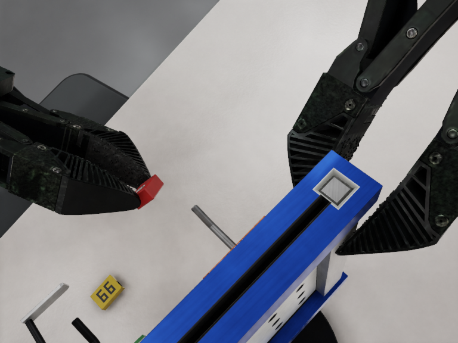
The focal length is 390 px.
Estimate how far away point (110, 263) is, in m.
0.413
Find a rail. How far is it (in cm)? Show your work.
Location: (260, 290)
Opposite edges: (239, 242), (290, 293)
Apparent size = √((290 - 239)² + (293 - 242)²) = 72 px
True size ≈ 2.8 cm
Distance = focal length · true size / apparent size = 390 · 2.8 / 72 = 15.2 cm
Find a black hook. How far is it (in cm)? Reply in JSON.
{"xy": [45, 301], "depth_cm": 22.5}
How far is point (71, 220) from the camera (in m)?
0.446
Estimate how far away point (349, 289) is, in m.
0.358
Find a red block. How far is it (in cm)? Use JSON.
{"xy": [144, 192], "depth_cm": 26.3}
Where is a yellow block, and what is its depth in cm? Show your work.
Location: (110, 283)
Opposite edges: (99, 285), (114, 299)
Apparent size = √((114 - 99)² + (299 - 285)²) = 21 px
True size ≈ 2.1 cm
Distance = focal length · true size / apparent size = 390 · 2.1 / 21 = 39.0 cm
